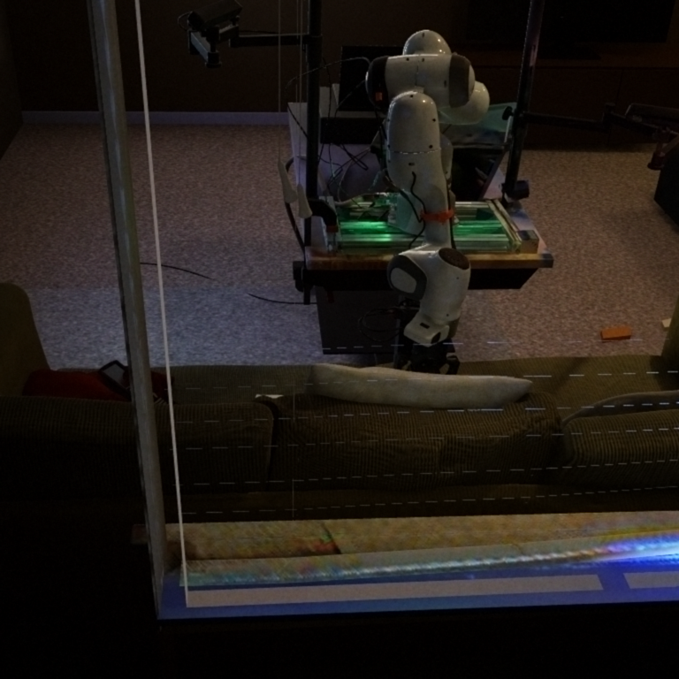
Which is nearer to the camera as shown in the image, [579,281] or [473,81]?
[473,81]

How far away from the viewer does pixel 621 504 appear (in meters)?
1.532

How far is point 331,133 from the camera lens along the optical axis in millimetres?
2894

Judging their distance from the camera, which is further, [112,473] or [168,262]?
[168,262]

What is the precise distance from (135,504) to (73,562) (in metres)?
0.164

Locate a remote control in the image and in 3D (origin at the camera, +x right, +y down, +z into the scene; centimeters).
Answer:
[118,370], at (-54.7, 7.5, 220.1)

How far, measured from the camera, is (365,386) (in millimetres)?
1548

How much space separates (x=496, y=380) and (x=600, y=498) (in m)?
0.269

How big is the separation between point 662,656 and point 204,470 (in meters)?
0.938

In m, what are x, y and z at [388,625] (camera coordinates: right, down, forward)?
(0.093, 0.544, 1.696)

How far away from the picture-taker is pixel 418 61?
1.800 metres

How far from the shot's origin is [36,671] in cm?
167.9

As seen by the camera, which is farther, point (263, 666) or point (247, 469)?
point (263, 666)

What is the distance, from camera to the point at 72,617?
5.261 feet

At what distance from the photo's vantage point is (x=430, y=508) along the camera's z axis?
1534 mm

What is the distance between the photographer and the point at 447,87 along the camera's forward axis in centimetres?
178.5

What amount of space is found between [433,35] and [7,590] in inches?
53.52

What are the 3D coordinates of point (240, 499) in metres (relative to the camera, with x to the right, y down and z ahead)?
(-0.166, 0.268, 1.500)
